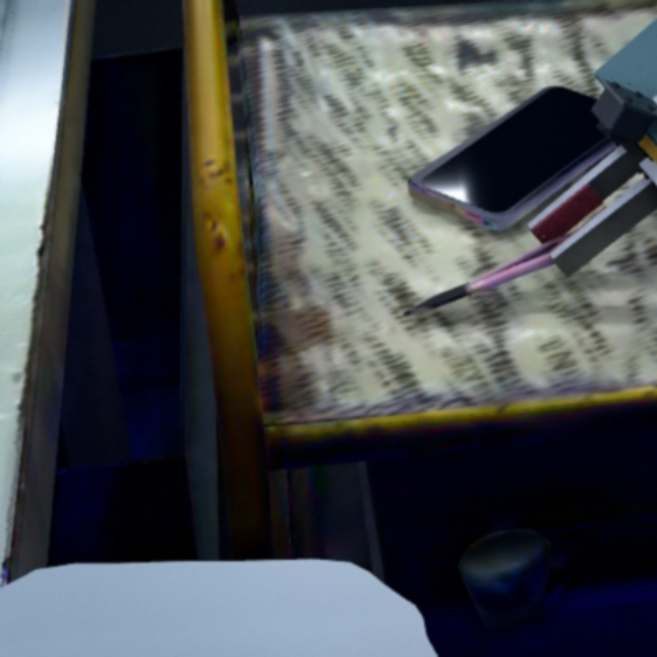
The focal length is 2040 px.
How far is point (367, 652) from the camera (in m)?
0.610
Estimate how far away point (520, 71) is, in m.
1.311
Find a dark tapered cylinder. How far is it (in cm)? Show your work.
Pixel: (492, 581)
Endpoints: (471, 595), (550, 558)
Size in the image = √((550 - 471)² + (595 - 558)²) = 87 px
Physical size ≈ 5.0 cm
Distance = focal length × physical size / size in the image = 2040 × 5.0 / 87 = 117.2 cm
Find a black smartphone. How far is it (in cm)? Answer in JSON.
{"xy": [498, 181], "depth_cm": 118.7}
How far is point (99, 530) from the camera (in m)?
1.328
